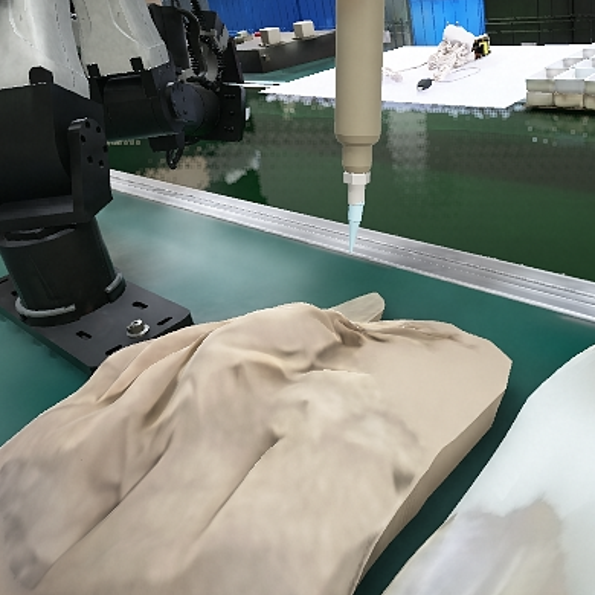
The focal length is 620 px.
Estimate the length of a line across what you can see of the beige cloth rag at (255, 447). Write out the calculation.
Real size ≈ 21.3 cm
Edge pixels: (1, 447), (474, 447)
Apparent size = 474 - 1 = 473 px
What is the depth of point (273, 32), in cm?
130.0
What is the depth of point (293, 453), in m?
0.240
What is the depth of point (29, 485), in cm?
25.6
